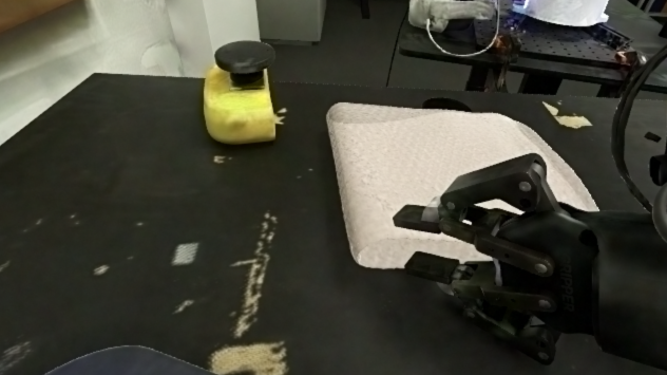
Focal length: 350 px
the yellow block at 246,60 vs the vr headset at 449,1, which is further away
The vr headset is more distant.
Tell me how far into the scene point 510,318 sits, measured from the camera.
24.9 centimetres from the camera.
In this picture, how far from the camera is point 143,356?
It's 17.9 centimetres away.
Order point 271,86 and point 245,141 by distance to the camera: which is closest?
Point 245,141 sits closer.
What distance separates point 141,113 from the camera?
The camera is 46.0 centimetres from point 141,113.
